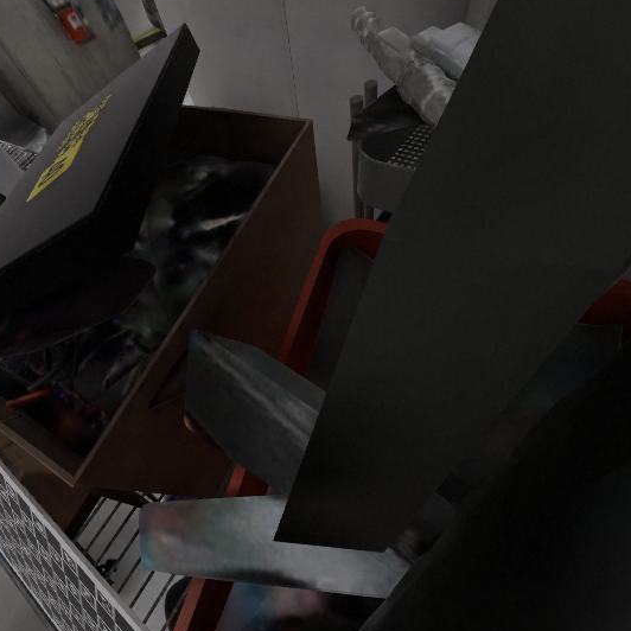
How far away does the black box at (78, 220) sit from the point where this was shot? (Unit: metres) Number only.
0.118

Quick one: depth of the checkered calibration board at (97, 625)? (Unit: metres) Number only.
0.198

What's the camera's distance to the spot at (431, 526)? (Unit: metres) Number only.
0.113

